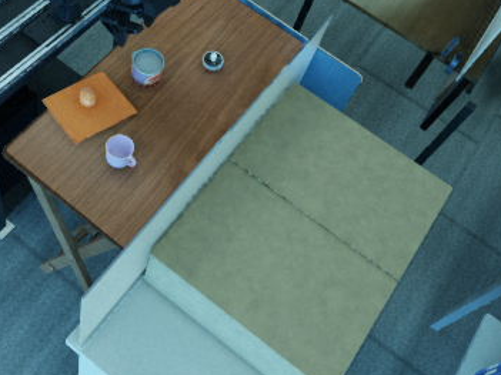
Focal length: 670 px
What's the actual width of the shipping box seen at (316,284)? (Unit: metres) No need to be exact.

0.4

With the gripper opened to 0.1m, will the light purple cup seen at (124,146) fit between the fingers? Return a boolean.

true

How much distance lies between the shipping box seen at (316,284) and the light purple cup seen at (124,146), point to point? (Unit: metres) No need to be exact.

0.4

What distance is the light purple cup seen at (124,146) from the camera at? (Unit: metres) No need to be exact.

1.3

